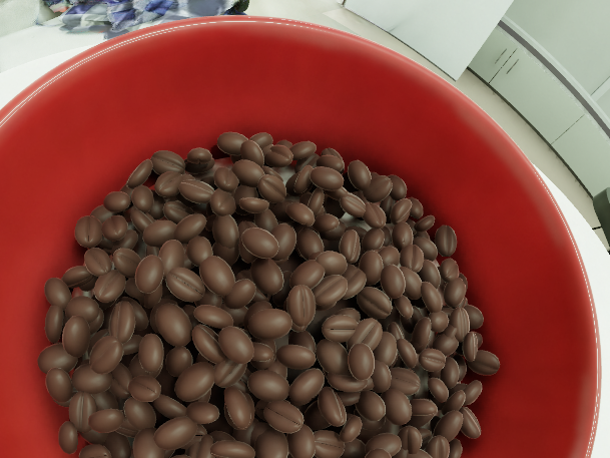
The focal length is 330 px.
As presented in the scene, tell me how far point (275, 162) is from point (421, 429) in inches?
3.51

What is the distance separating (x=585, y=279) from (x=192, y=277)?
0.107m

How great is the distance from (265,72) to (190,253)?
0.190ft

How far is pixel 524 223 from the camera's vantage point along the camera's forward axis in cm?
8.5

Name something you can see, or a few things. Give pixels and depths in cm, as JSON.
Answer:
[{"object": "coffee bean", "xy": [148, 275], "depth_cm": 6.7}]

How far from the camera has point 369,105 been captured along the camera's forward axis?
100 millimetres

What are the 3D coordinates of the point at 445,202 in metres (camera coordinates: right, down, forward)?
(0.048, -0.009, 0.105)

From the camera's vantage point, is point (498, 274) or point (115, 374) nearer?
point (115, 374)

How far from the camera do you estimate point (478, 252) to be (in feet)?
0.325

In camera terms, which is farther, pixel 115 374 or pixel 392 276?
pixel 392 276

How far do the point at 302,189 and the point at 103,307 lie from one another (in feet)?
0.214

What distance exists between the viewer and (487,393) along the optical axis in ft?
0.267

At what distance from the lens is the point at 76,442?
0.049 meters

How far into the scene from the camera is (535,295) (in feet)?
0.264

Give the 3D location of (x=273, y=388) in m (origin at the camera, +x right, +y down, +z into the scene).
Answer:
(-0.007, 0.037, 0.069)

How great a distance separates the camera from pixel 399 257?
3.71 inches

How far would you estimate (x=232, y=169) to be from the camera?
9.4 centimetres
